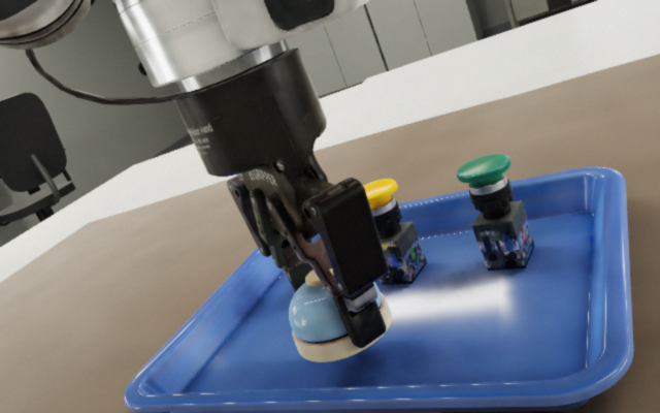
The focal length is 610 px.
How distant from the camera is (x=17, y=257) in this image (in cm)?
122.6

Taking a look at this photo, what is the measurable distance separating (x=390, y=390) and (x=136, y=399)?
0.19 meters

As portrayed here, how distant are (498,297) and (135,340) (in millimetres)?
347

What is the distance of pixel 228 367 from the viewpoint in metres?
0.46

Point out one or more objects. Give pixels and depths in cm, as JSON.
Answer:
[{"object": "green button", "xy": [491, 199], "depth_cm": 42.1}]

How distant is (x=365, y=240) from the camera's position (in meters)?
0.31

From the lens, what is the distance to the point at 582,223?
0.46 metres

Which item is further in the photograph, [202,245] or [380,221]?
[202,245]

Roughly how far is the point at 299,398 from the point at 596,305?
0.574ft

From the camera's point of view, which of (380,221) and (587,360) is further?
(380,221)

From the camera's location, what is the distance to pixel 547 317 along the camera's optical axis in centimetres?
37.1

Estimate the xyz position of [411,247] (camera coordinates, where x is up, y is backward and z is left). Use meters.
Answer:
(-0.032, -0.478, -0.064)

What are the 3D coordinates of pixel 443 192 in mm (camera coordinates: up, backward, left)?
(14, -628, -118)

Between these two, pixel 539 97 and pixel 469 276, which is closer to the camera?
pixel 469 276

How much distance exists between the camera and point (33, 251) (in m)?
1.22

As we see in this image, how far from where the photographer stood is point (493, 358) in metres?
0.35

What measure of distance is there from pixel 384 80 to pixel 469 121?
636 millimetres

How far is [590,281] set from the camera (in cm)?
38.9
